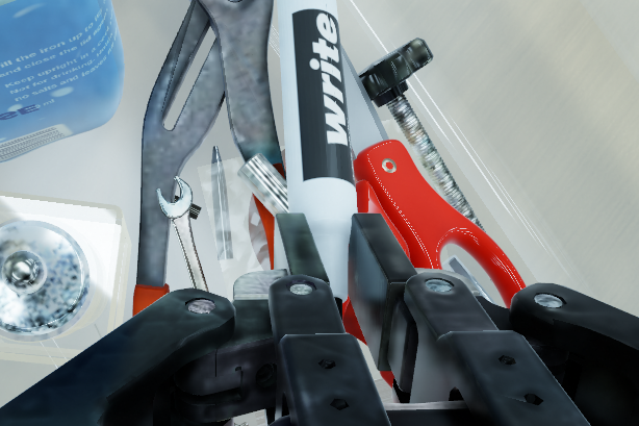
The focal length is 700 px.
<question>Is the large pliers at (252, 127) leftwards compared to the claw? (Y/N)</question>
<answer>Y</answer>
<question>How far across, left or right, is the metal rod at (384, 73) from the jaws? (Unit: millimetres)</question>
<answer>right 28 millimetres</answer>
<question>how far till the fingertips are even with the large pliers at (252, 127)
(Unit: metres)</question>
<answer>0.072 metres</answer>
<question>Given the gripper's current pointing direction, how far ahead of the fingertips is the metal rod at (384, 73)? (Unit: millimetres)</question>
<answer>68 millimetres</answer>
